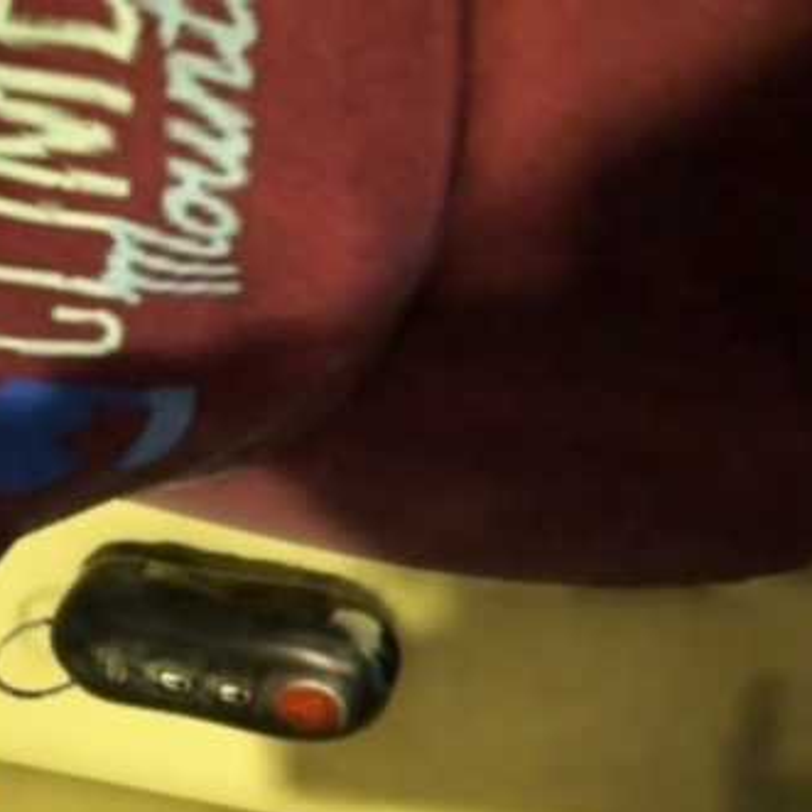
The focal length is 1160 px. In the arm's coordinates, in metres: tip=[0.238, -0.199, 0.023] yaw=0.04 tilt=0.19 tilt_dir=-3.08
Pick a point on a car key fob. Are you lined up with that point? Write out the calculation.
Car key fob: at (153, 621)
Spot straight below the gripper: (604, 329)
Gap right in the image ≈ -0.075 m
Gap up in the image ≈ -0.081 m
Image right, in the arm's axes = (cos(yaw), sin(yaw)) = (cos(0.04), sin(0.04)) = (0.999, 0.040)
Image up, in the arm's axes = (-sin(yaw), cos(yaw)) = (-0.040, 0.999)
Move = gap right × image right + gap up × image up = -0.075 × (0.999, 0.040) + (-0.081) × (-0.040, 0.999) = (-0.072, -0.084) m
Target = tip + move = (0.238, -0.199) + (-0.072, -0.084) = (0.166, -0.283) m
Length of the move = √((-0.072)² + (-0.084)²) = 0.111 m
Lined up (within 0.02 m)? 0.111 ≥ 0.02, so no
